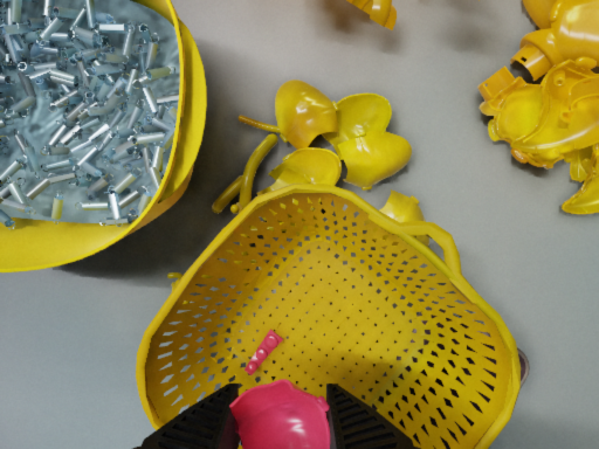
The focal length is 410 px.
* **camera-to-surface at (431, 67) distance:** 27 cm
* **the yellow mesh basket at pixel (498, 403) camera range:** 20 cm
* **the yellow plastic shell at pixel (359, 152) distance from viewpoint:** 25 cm
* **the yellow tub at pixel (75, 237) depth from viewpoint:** 22 cm
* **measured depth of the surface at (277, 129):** 27 cm
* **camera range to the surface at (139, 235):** 28 cm
